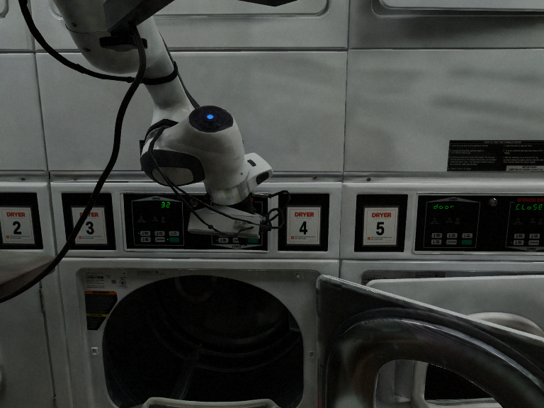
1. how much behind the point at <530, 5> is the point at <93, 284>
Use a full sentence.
From the camera, the point at <93, 284> is more distant than the point at <530, 5> by 198 millimeters.
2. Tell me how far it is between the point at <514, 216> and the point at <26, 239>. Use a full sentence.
The distance from the point at <514, 216> to the point at <26, 239> is 1142 millimeters.
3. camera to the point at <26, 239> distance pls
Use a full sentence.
Judging by eye, the point at <26, 239> is 1016 millimeters from the camera.
